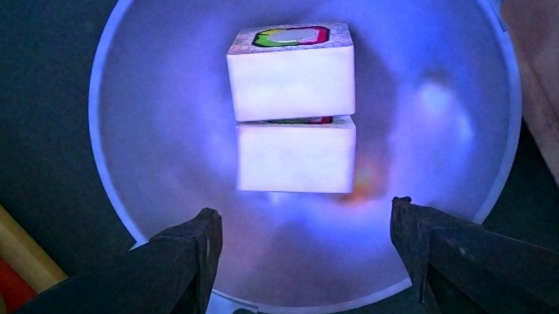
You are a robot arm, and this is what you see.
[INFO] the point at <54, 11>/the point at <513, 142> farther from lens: The point at <54, 11>.
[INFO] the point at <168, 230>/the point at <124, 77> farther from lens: The point at <124, 77>.
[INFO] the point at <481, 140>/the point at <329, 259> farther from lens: The point at <329, 259>.
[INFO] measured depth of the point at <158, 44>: 16.5 centimetres.
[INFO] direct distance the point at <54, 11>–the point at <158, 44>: 5.5 centimetres.
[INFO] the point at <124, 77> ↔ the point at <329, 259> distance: 9.3 centimetres.
